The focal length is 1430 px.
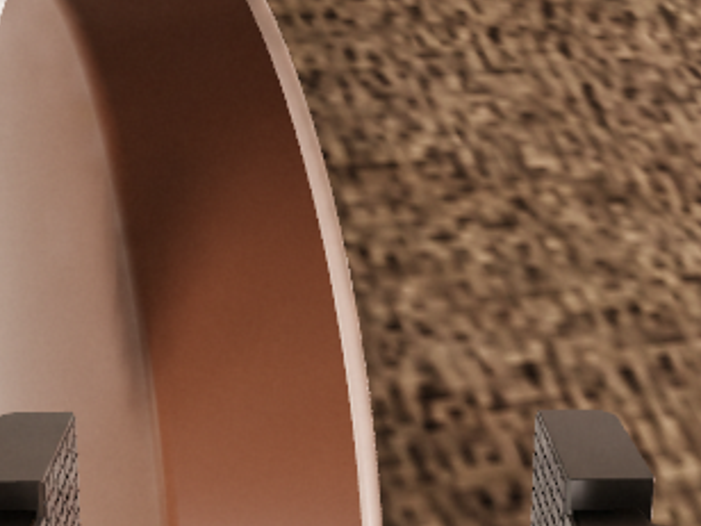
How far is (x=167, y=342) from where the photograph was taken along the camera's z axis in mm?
152

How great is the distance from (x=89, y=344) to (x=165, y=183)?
0.03 metres

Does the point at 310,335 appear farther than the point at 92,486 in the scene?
No

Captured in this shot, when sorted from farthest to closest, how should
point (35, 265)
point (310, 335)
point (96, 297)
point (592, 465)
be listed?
point (35, 265)
point (96, 297)
point (310, 335)
point (592, 465)

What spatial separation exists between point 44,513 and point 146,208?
0.04 m

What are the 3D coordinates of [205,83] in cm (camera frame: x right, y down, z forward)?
(-1.7, -2.1, 16.5)

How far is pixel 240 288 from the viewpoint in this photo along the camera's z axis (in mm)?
154

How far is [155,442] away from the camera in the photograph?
15.2 centimetres

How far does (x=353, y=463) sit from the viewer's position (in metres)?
0.15

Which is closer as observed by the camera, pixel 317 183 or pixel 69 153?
pixel 317 183

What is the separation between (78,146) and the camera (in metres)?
0.18

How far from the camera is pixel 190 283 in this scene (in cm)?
15.4

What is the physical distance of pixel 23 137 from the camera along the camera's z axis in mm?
217

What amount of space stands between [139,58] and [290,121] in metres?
0.02

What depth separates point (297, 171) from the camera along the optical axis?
0.520 feet

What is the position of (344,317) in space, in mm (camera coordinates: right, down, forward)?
(-1, 6, 152)

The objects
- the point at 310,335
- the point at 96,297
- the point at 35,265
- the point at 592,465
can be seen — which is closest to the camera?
the point at 592,465

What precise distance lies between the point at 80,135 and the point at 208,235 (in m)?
0.03

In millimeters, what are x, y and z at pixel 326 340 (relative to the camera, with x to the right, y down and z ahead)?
(-3, 8, 153)

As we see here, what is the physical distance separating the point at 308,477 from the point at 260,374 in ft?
0.04

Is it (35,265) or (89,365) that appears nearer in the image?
(89,365)

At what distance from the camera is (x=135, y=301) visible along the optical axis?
0.15 metres
